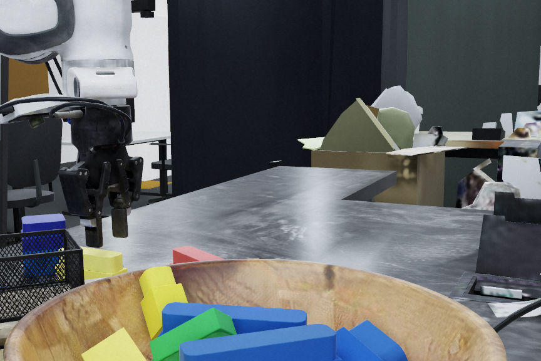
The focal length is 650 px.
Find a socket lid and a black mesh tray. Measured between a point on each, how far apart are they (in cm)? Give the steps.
Socket lid: at (501, 236), depth ≈ 91.7 cm
Black mesh tray: at (73, 250), depth ≈ 60.2 cm
Offset in the image plane ≈ 52.9 cm
Depth offset = 91.7 − 60.2 = 31.5 cm
Distance = √(offset in the image plane² + depth offset²) = √(52.9² + 31.5²) = 61.6 cm
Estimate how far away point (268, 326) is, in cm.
53.8
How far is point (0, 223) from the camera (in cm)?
238.5
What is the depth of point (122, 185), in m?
0.831
